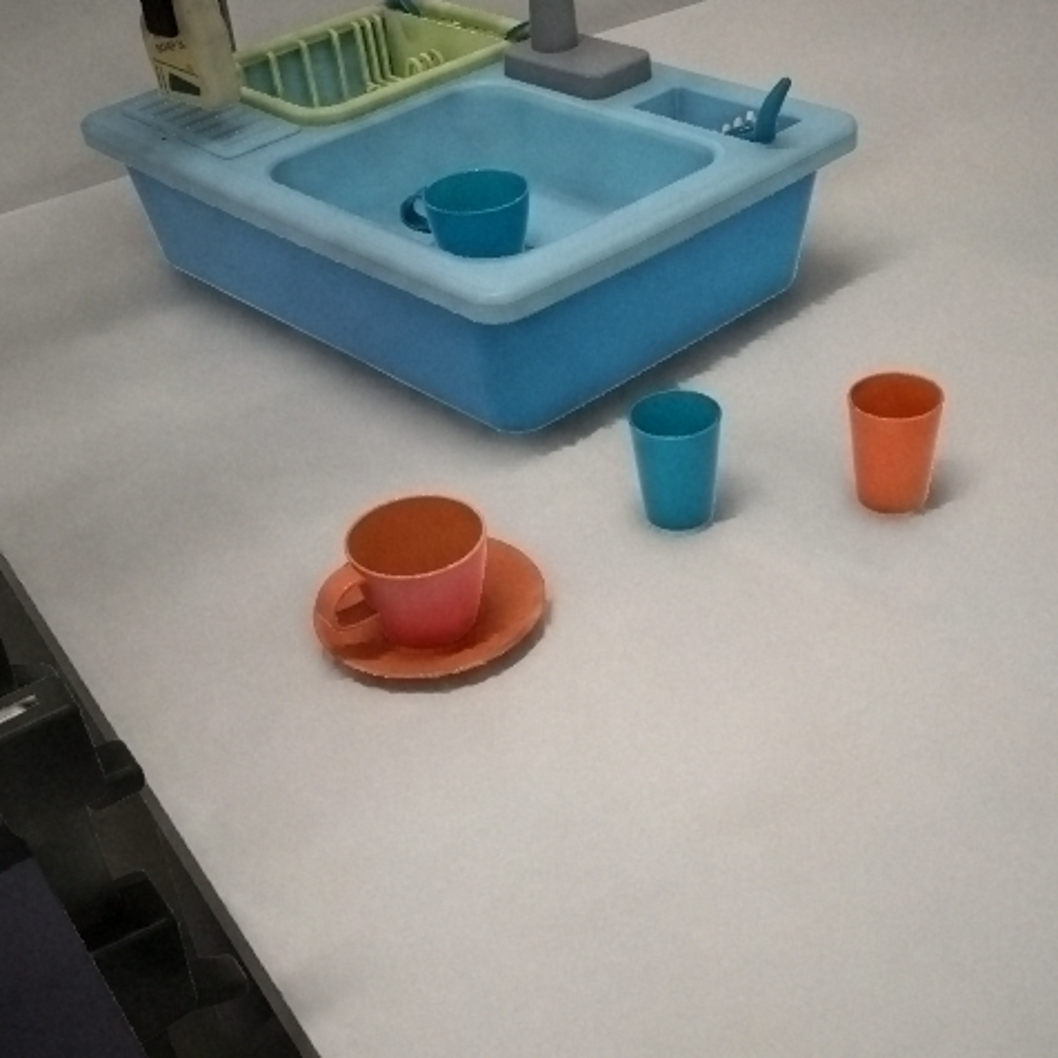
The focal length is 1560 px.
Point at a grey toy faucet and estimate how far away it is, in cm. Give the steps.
Position in the image: (534, 61)
Edges: (531, 30), (650, 63)
Apparent size = √((650 − 531)² + (63 − 30)²) = 123 px
Actual size ≈ 7.3 cm
Depth = focal length × actual size / apparent size = 1560 × 7.3 / 123 = 92.6 cm
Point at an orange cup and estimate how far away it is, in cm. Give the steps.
Position in the image: (421, 603)
Edges: (388, 638), (424, 493)
Apparent size = √((424 − 388)² + (638 − 493)²) = 149 px
Actual size ≈ 6.3 cm
Depth = focal length × actual size / apparent size = 1560 × 6.3 / 149 = 66.0 cm
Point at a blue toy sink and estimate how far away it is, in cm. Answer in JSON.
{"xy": [605, 223], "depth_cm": 74.5}
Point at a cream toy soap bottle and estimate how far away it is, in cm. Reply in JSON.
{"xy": [201, 78], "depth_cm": 85.5}
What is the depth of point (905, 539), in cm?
67.9
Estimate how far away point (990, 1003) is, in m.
0.482
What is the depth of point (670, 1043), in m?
0.481
